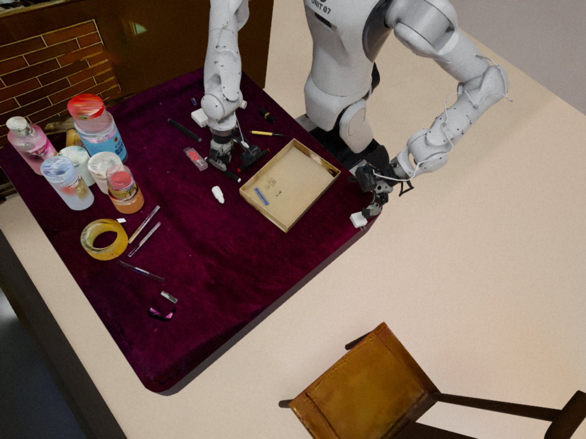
**Can you tell how far the yellow tape roll @ 86,236 is from the camera? [centimetres]**
93.7

**What's farther from the viewpoint: the orange jar @ 127,206 or the shallow rectangular tray @ 288,177?**
shallow rectangular tray

**I'd like the distance from the camera to the pale cylindrical container @ 72,180. [centimetres]**
91.4

**If I'm looking through this camera, how far away is the point at 335,8? [centimetres]**
90.2

**For this image, determine the depth of the point at 416,11. [centimetres]**
83.8

**Please report the distance between the lens and the point at 278,206. [centimetres]**
113.5

**What distance is the point at 348,22 from the camera at? [centimetres]**
91.1

**The point at 285,147 further away than the point at 479,97? True or false?**
true

